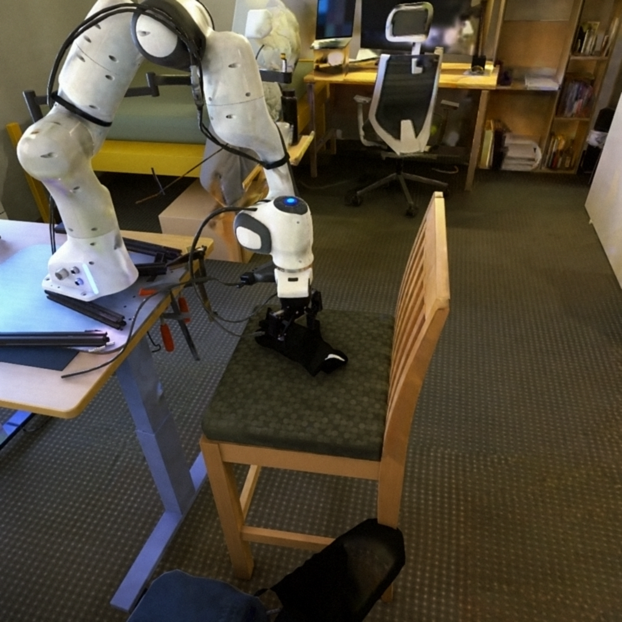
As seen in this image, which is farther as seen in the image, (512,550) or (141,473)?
(141,473)

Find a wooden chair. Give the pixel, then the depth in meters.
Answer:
(274,415), 1.093 meters

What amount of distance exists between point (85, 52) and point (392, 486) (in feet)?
3.412

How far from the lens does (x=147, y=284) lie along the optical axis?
1.251m

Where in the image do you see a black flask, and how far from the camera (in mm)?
(287, 99), 2720 mm

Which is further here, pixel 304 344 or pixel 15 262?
pixel 15 262

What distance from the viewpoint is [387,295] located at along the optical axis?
2640 millimetres

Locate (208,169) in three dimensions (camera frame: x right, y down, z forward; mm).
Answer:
(-542, -748, 2626)

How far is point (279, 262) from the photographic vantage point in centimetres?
103.1

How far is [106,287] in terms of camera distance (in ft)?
3.737

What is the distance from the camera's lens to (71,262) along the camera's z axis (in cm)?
111.3

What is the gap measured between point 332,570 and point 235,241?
81.77 inches

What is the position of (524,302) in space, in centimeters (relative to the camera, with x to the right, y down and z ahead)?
(109.9, -4.5, 255.2)

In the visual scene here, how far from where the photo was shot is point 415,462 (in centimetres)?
180.7

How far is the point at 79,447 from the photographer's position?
6.269 ft

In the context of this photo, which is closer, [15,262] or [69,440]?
[15,262]

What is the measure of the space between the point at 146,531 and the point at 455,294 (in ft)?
5.996

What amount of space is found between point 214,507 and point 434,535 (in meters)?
0.732

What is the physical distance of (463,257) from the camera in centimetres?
292.0
